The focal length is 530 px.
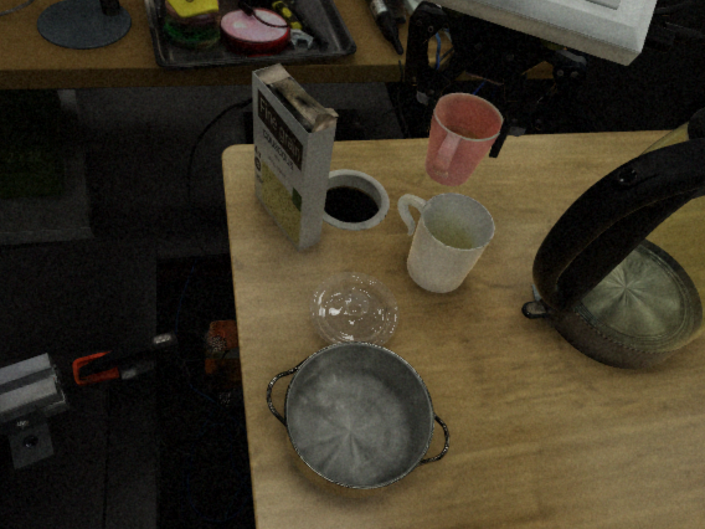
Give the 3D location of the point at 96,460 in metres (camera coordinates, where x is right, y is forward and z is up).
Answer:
(-0.236, 0.478, -0.180)

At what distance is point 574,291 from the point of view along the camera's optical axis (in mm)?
514

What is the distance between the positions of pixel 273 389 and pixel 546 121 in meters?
0.326

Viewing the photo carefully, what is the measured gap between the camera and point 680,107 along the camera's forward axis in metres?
1.572

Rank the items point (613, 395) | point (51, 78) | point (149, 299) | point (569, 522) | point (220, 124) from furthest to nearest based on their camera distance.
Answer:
point (220, 124) → point (51, 78) → point (149, 299) → point (613, 395) → point (569, 522)

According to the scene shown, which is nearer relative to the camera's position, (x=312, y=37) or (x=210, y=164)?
(x=312, y=37)

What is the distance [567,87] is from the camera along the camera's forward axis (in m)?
0.409

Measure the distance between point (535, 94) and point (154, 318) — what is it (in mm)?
1898

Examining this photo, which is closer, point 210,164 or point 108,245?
point 108,245

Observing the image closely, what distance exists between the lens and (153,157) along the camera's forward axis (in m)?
1.544

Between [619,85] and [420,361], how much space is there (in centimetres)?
167.9

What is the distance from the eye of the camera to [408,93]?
77.73 inches

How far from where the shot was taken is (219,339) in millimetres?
1239

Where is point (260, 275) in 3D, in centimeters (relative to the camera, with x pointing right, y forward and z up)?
(-9.6, 54.7, -1.1)

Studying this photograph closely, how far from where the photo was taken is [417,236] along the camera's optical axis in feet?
1.736

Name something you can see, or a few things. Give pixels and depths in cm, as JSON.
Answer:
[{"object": "narrow box", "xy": [291, 180], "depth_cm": 50.6}, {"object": "electric kettle", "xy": [602, 294], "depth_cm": 49.3}, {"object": "silver metal container", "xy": [349, 389], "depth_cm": 48.8}, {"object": "pink cup", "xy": [459, 138], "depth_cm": 44.8}, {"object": "clear lid", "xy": [341, 307], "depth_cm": 52.8}, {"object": "toy sandwich", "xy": [205, 42], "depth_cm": 87.3}]

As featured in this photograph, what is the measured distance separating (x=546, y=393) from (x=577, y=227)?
18.4cm

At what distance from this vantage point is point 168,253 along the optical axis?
4.462ft
